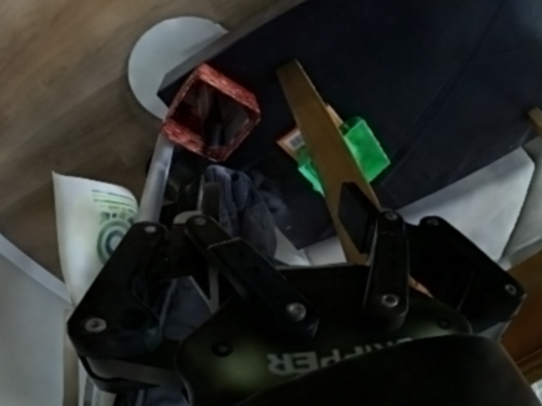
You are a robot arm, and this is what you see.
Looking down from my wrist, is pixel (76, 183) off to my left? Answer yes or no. yes
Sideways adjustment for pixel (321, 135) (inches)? right: 3 in
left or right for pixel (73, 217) left
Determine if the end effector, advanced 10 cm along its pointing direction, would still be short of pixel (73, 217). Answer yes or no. yes
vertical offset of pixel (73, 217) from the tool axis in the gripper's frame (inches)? down: 5 in
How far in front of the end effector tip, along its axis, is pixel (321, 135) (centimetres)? 19 cm
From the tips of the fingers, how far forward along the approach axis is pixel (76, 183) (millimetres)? 284 mm
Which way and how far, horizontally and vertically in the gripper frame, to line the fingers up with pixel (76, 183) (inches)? left: 11 in, then down: 5 in
